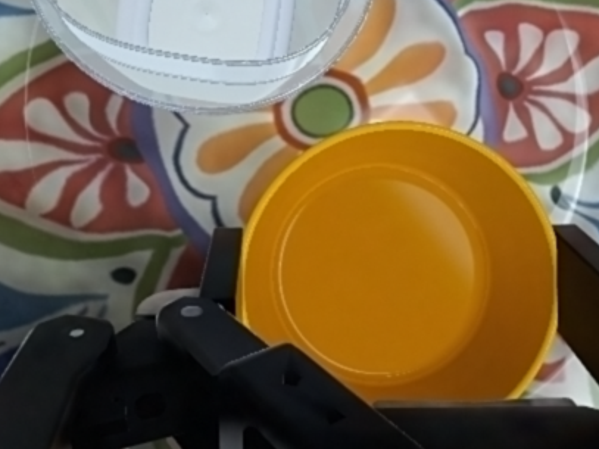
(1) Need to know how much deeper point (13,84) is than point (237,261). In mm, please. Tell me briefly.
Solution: 37 millimeters.
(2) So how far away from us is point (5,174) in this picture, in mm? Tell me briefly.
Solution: Roughly 172 millimeters from the viewpoint.
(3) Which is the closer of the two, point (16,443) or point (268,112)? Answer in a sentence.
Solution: The nearer one is point (16,443).
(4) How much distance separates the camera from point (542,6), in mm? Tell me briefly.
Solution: 198 millimeters from the camera.
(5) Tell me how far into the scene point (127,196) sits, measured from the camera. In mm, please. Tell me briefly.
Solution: About 180 millimeters from the camera.
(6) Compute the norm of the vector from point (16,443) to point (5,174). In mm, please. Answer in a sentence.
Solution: It comes to 106 millimeters.
